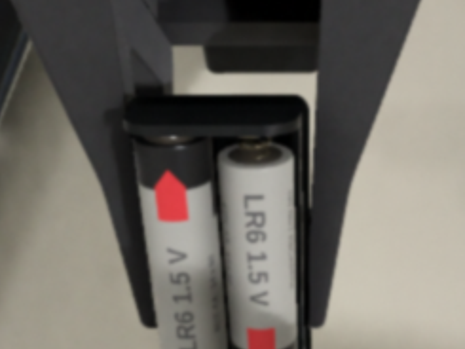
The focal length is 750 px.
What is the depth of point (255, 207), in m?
0.136
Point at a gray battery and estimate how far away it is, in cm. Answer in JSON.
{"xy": [251, 247], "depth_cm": 14.0}
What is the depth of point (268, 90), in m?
0.348
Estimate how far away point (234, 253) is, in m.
0.143
